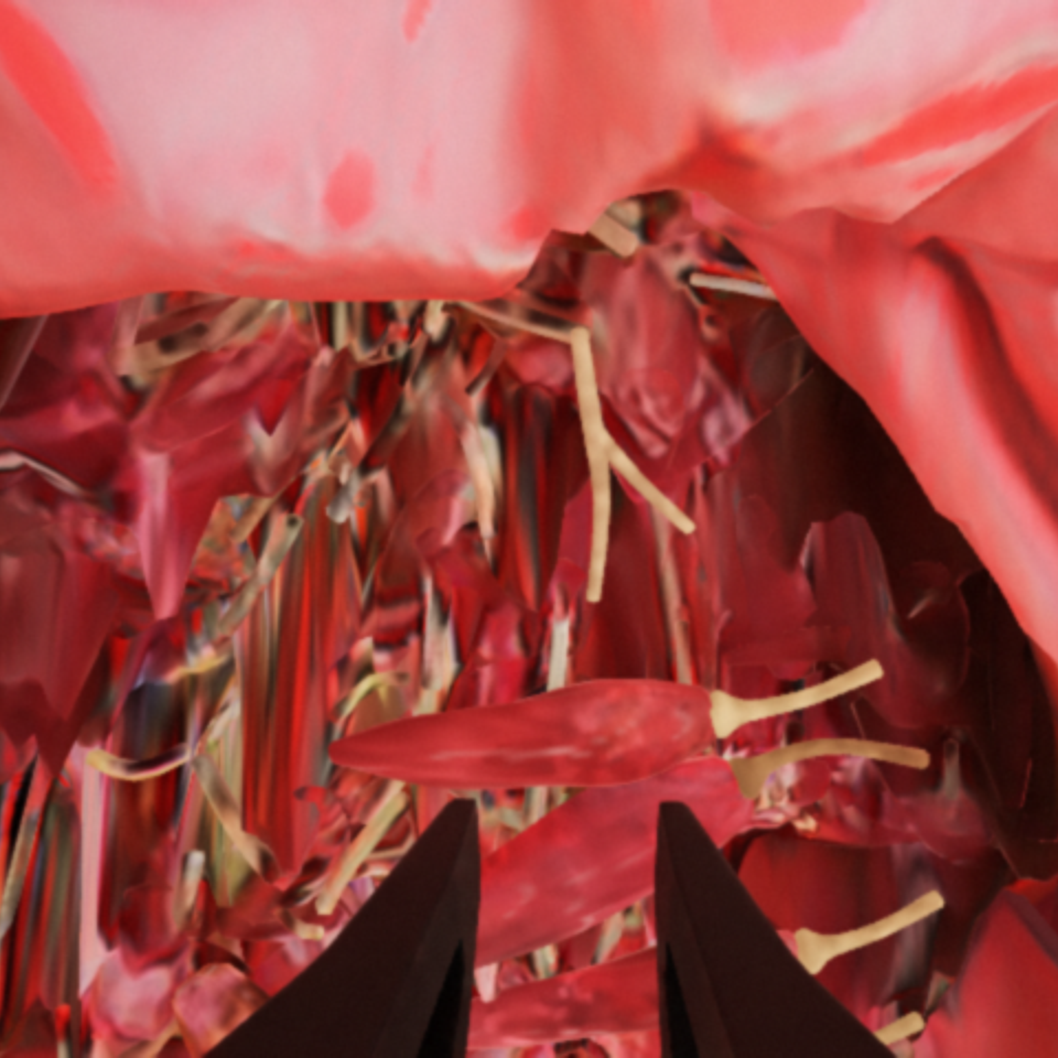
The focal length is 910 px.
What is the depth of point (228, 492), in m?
0.206
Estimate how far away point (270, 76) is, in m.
0.119
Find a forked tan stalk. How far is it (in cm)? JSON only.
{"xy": [594, 439], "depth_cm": 18.9}
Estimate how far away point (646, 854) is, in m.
0.202
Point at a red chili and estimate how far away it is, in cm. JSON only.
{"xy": [501, 741], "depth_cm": 19.2}
